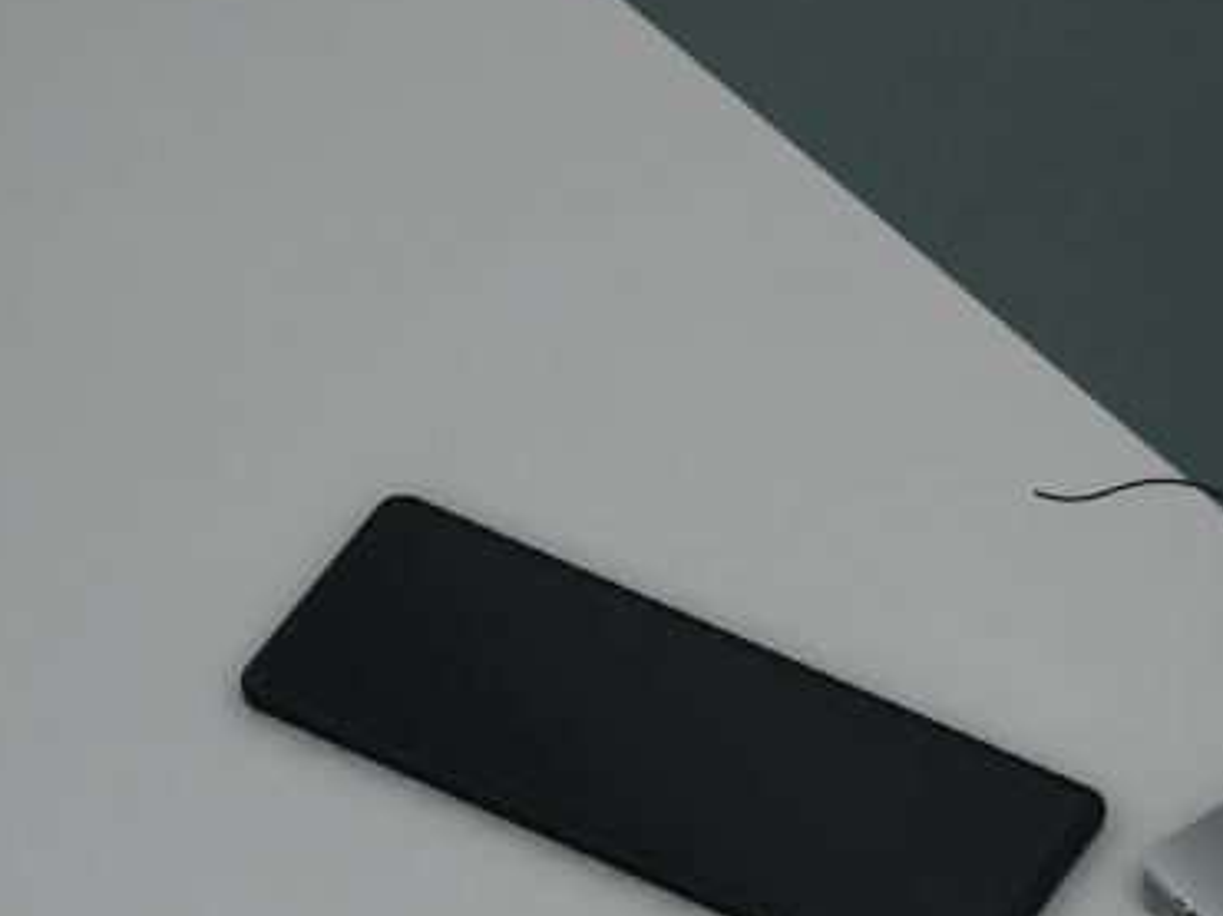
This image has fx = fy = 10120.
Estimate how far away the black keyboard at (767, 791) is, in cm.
454.3
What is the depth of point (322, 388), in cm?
447.7
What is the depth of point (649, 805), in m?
4.301
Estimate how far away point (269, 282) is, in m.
4.520
